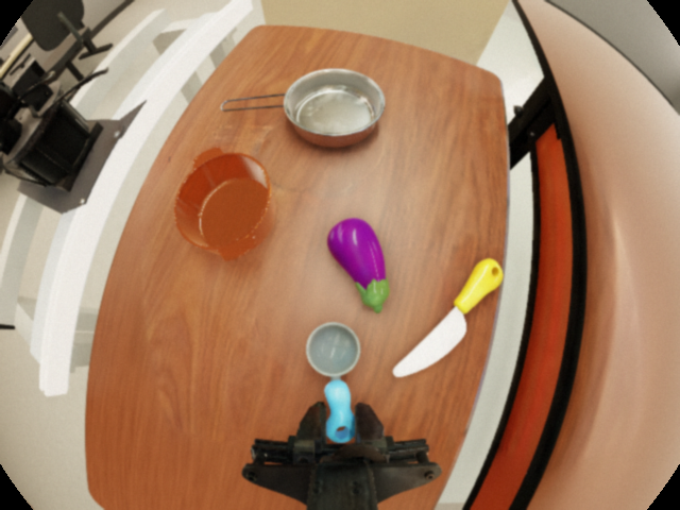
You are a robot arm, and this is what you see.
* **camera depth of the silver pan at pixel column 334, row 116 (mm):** 264
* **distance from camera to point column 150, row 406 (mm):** 192
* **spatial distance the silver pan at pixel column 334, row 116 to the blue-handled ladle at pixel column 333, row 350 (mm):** 227
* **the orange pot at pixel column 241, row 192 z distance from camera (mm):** 240
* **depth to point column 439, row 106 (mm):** 273
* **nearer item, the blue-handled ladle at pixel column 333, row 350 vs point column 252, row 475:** point column 252, row 475
